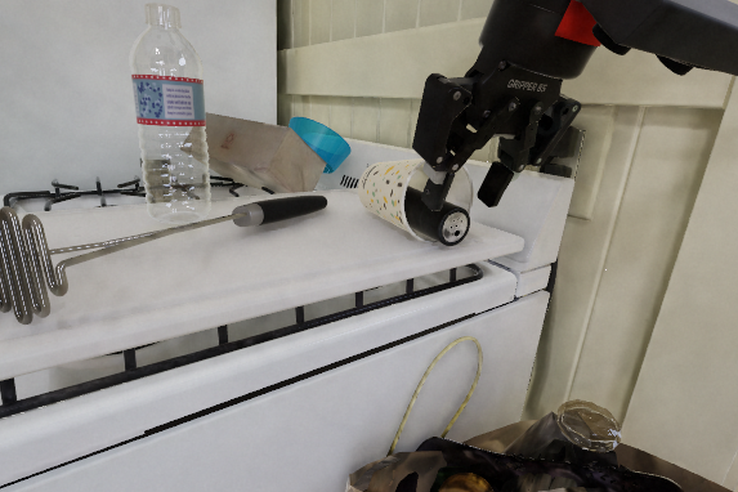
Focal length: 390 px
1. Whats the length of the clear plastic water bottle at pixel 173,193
It's 7 in long.
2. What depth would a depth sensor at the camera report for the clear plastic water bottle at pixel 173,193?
15 in or so.
